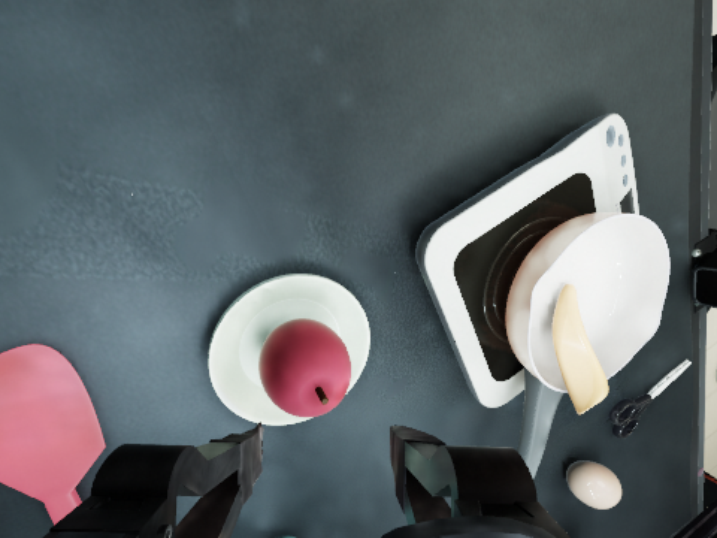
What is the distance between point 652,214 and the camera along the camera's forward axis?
1.132 ft

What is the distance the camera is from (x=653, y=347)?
1.336ft

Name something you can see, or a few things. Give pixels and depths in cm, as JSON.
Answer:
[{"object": "toy apple", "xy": [305, 368], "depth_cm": 18.7}, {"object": "egg", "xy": [586, 483], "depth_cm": 37.9}, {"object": "pinkish red flat utensil", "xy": [21, 443], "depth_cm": 19.1}]

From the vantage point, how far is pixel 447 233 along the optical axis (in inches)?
8.80

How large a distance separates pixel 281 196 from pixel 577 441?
386mm

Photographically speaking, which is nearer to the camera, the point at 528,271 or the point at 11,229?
the point at 11,229

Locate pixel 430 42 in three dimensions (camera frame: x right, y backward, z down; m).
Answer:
(0.040, -0.222, -0.127)

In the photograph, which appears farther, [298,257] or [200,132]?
[298,257]

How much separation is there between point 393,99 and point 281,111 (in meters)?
0.066

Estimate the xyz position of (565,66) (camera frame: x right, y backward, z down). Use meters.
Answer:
(0.135, -0.265, -0.133)

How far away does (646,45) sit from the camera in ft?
0.943

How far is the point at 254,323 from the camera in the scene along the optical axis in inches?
8.86

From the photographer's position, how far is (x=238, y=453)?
135mm

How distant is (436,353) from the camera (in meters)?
0.293

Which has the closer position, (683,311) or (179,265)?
(179,265)

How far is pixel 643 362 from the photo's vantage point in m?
0.408

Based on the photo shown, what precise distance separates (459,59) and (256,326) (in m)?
0.197

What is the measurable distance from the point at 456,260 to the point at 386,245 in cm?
4.4
